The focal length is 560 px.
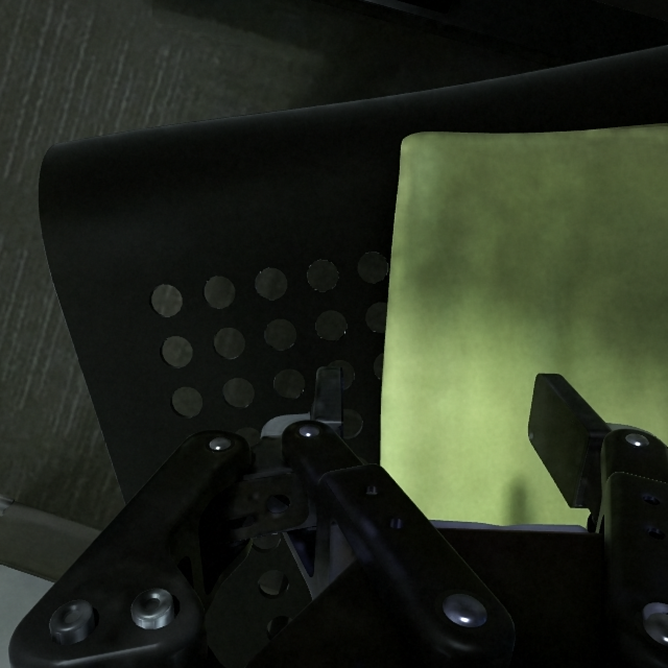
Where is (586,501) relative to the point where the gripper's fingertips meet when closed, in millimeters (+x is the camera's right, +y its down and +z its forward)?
(29, 21, -39)

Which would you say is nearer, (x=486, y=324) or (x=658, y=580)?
(x=658, y=580)

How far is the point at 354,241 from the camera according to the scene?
240 mm

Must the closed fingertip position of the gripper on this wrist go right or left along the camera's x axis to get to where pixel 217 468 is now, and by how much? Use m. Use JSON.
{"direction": "left", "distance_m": 0.053}

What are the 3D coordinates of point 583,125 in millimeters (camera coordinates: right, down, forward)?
(109, -91, 246)

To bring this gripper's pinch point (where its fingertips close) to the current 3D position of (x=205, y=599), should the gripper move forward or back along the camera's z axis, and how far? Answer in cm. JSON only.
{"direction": "back", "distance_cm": 6.7}

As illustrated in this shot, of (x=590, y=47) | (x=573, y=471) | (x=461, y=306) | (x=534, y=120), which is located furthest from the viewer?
(x=590, y=47)

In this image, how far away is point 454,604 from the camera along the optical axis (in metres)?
0.071

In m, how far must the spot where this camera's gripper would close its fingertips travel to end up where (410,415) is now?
0.059

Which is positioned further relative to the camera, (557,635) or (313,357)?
(313,357)

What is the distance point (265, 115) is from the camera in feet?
0.901

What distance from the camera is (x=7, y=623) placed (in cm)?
53.5

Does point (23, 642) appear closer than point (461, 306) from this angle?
Yes

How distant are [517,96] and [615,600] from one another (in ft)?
0.789

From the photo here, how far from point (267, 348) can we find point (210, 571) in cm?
13.4

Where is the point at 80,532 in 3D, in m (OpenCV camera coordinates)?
(-0.316, 0.248, 0.701)

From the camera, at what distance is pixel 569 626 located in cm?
7.7

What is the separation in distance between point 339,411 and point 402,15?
54.5 cm

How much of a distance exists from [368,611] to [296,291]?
0.172 metres

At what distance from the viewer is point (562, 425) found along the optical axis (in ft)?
0.477

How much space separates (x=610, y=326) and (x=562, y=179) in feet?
0.204

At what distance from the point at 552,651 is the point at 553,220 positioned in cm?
18.2

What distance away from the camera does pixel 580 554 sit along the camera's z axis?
9.0 centimetres

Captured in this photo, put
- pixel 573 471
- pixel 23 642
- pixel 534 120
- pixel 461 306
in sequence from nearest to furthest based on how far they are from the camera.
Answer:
pixel 23 642 < pixel 573 471 < pixel 461 306 < pixel 534 120

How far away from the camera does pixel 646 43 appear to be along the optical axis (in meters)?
0.554

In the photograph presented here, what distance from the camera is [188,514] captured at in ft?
0.314

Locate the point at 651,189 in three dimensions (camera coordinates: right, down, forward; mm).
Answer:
(125, -57, 220)
